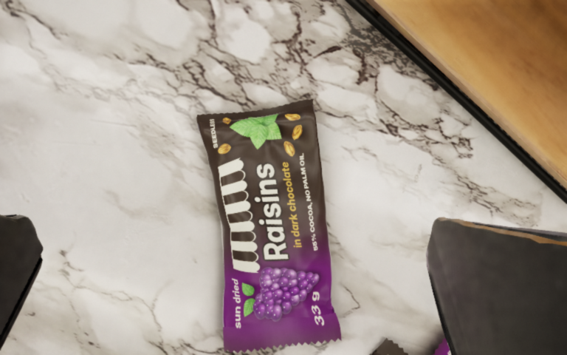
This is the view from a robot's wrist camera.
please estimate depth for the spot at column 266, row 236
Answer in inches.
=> 9.7in
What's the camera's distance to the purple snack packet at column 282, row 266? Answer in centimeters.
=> 24.8cm
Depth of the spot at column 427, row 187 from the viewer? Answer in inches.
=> 10.6in
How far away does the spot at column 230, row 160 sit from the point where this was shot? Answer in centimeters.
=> 24.6cm
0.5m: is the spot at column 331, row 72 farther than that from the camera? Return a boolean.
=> false
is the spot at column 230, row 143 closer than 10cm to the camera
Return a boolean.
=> false
